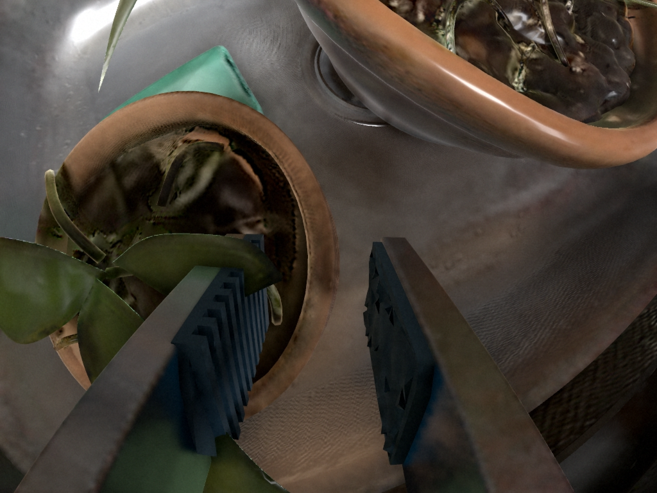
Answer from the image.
Q1. How far off is the spot at pixel (517, 119) from whoever took this picture?
[1] 6.9 centimeters [2] 4.2 centimeters
A1. [1] 6.9 centimeters

Q2. Estimate the distance that separates the spot at pixel (25, 126) and the spot at pixel (307, 400).
[1] 24.6 centimeters [2] 11.5 centimeters
A2. [1] 24.6 centimeters

Q3. I want to know how far the spot at pixel (255, 82) is from the spot at pixel (558, 119).
[1] 16.9 centimeters [2] 7.5 centimeters [3] 11.2 centimeters
A3. [1] 16.9 centimeters

Q4. Say the depth of the spot at pixel (305, 119).
[1] 11.5 centimeters [2] 17.9 centimeters
A4. [2] 17.9 centimeters

Q5. Any idea how far the spot at pixel (305, 119) is from the spot at pixel (256, 185)?
[1] 3.6 centimeters [2] 10.3 centimeters [3] 17.5 centimeters [4] 6.1 centimeters
A5. [2] 10.3 centimeters

